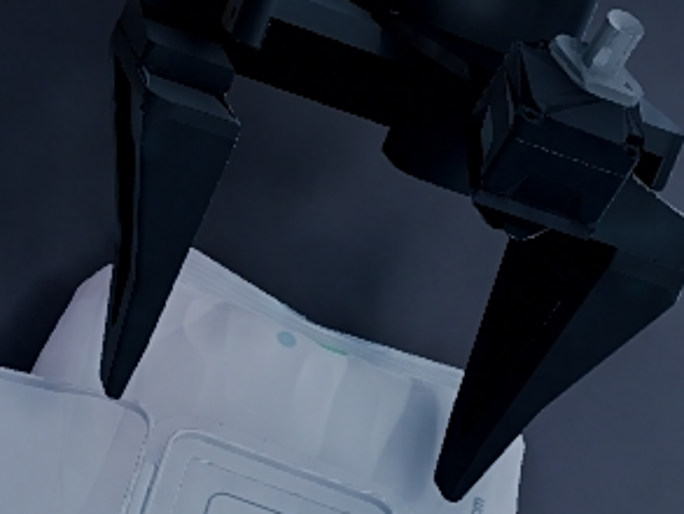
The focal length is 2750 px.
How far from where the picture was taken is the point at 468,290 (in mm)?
737

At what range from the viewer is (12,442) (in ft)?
2.062

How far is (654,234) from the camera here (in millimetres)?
593

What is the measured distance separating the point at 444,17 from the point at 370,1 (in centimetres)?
1.7

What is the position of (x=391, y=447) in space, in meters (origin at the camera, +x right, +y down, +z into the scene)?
(0.012, 0.045, 0.655)

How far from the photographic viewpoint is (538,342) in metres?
0.612

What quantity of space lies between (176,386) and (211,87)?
0.301 feet

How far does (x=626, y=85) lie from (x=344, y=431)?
0.164 meters

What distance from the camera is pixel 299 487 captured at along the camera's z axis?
639mm

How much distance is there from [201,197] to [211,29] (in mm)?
52

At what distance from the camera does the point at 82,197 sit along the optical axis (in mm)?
715

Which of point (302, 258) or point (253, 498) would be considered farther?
point (302, 258)

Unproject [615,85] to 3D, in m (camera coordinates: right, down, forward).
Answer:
(0.051, -0.032, 0.514)

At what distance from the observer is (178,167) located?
0.570 meters

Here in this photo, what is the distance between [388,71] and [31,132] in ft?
0.451

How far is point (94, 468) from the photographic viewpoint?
24.64 inches

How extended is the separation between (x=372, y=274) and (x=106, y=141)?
7.8 centimetres

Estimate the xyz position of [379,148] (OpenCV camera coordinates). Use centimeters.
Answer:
(1.0, -3.0, 75.5)

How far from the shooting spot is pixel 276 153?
0.743 meters
